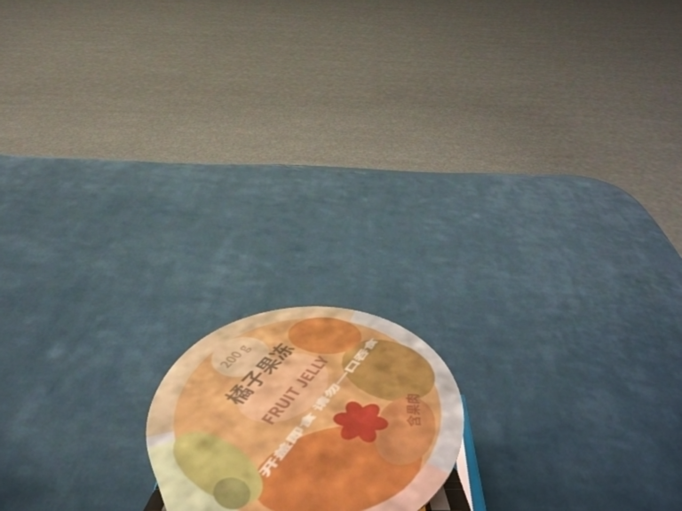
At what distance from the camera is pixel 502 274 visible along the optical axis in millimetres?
459

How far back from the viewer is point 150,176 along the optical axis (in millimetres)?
585

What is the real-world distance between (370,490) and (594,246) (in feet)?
1.320

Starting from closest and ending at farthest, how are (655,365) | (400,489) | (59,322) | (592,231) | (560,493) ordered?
1. (400,489)
2. (560,493)
3. (655,365)
4. (59,322)
5. (592,231)

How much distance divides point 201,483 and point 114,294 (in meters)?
0.315

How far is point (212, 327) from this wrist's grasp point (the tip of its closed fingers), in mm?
225

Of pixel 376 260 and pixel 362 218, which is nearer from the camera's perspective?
pixel 376 260

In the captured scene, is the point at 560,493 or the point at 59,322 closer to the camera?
the point at 560,493

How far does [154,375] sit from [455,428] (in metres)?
0.255

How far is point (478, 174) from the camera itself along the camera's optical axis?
594 millimetres

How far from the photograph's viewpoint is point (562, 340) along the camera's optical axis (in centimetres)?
40.0

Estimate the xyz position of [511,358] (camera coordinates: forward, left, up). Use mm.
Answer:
(386, -109, -66)

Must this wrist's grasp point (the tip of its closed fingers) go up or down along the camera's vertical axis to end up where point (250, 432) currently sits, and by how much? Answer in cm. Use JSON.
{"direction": "up", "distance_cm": 2.3}

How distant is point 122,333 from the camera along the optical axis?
403mm

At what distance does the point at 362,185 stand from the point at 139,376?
0.939ft

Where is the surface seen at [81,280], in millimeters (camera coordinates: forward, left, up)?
(449, 194, -19)

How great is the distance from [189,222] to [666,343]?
37.7cm

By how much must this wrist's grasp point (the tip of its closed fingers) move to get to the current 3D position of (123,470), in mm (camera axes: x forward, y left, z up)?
(119, 105, -42)

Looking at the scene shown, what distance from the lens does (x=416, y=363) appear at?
0.613 feet

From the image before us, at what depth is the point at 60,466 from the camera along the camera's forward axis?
0.318 m

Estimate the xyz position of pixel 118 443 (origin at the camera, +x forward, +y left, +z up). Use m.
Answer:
(0.331, 0.123, -0.103)

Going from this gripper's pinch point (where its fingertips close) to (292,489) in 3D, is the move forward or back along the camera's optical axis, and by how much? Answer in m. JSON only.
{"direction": "back", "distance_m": 0.048}

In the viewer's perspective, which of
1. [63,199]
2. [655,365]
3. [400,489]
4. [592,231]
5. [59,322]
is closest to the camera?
[400,489]

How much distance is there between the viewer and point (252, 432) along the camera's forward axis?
16.4cm

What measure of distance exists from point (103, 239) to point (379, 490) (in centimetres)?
40.9

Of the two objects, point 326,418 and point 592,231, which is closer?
point 326,418

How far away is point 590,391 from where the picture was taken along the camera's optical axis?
0.363 meters
